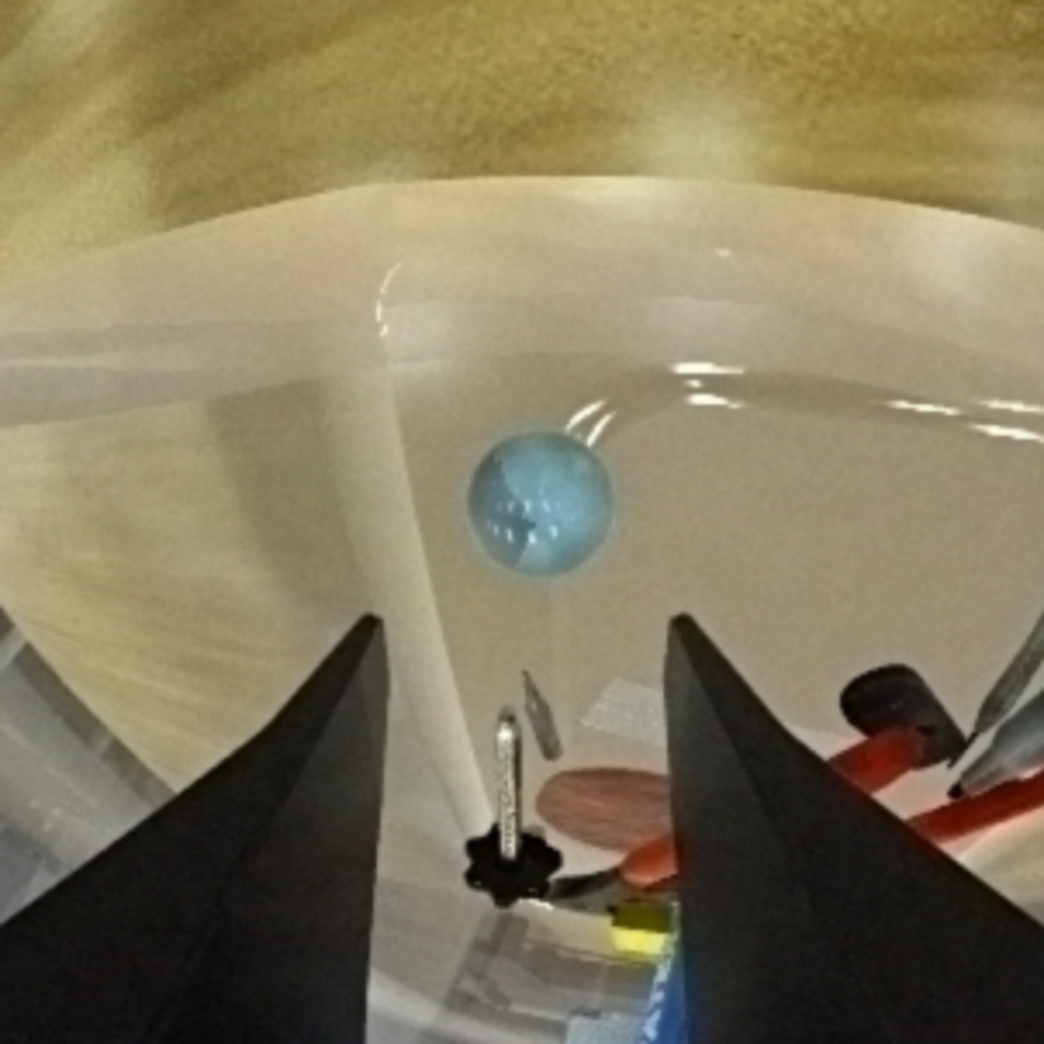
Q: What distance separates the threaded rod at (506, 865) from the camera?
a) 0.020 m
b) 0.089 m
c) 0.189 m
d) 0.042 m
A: c) 0.189 m
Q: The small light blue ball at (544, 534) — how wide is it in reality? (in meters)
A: 0.022 m
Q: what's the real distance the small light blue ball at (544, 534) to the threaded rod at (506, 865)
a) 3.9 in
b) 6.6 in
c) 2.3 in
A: b) 6.6 in
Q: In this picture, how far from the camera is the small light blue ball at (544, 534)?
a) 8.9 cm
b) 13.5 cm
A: a) 8.9 cm
